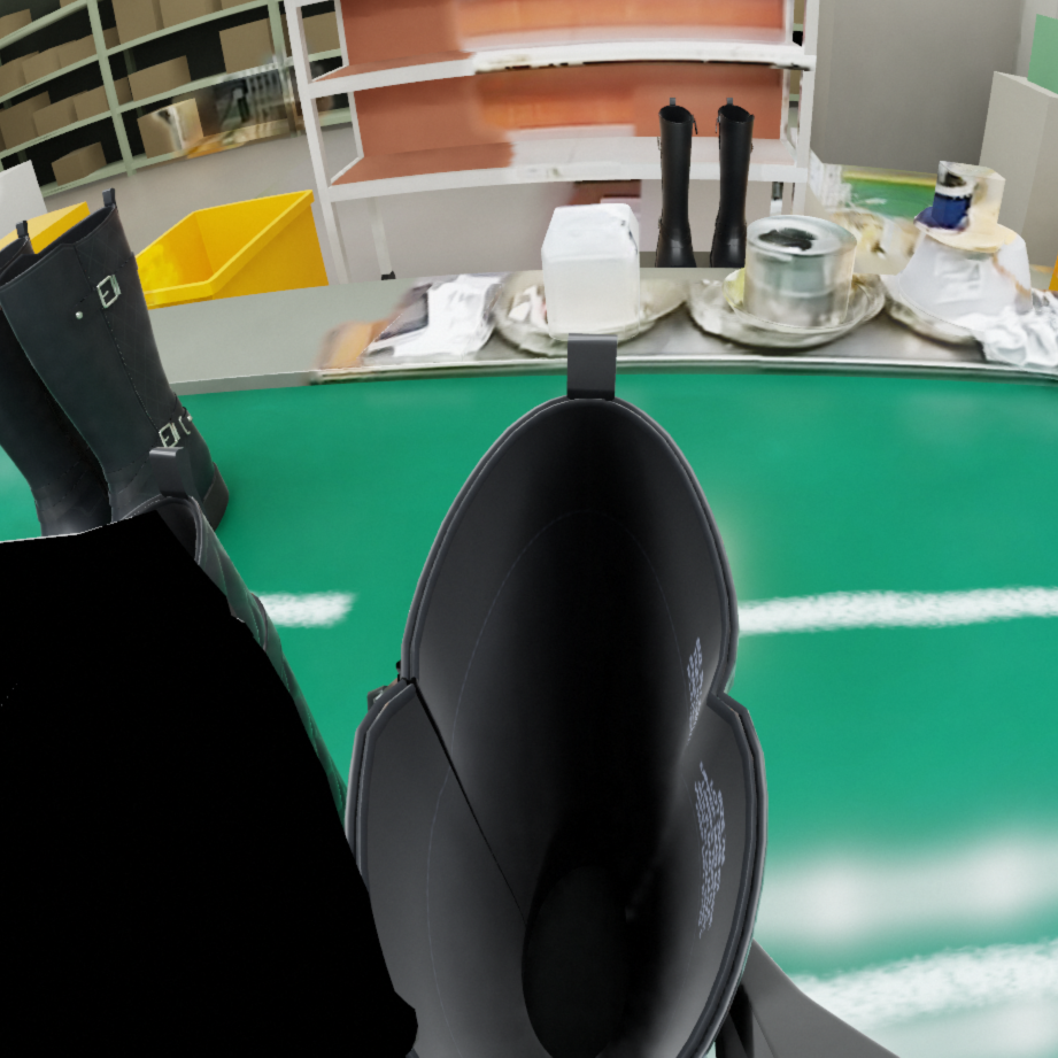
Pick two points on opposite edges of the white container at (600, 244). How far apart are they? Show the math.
True span ≈ 10.8 cm
Edge pixels: (543, 273), (639, 271)
Span in the image = sqrt((639 - 543)^2 + (273 - 271)^2) = 96 px
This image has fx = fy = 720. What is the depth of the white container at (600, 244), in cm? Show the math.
Depth = focal length * true span / span in the image = 720 * 10.8 / 96 = 81.0 cm
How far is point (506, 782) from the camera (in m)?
0.19
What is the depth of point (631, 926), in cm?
21.7
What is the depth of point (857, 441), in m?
0.72
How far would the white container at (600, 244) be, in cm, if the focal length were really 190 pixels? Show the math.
Depth = focal length * true span / span in the image = 190 * 10.8 / 96 = 21.4 cm
